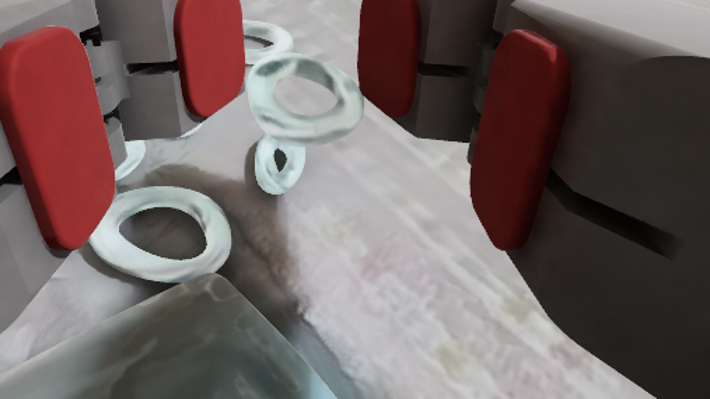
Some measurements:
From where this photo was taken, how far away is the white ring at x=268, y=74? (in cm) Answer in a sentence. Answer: The distance from the camera to the white ring at x=268, y=74 comes out to 13.8 cm.
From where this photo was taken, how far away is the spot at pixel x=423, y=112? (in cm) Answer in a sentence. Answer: The distance from the camera to the spot at pixel x=423, y=112 comes out to 10.7 cm.
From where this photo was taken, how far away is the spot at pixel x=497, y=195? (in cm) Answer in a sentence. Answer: The distance from the camera to the spot at pixel x=497, y=195 comes out to 7.0 cm.
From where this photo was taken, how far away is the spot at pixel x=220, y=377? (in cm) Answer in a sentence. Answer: The distance from the camera to the spot at pixel x=220, y=377 comes out to 11.5 cm.
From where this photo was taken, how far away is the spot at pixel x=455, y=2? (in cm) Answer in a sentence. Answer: The distance from the camera to the spot at pixel x=455, y=2 comes out to 9.4 cm.
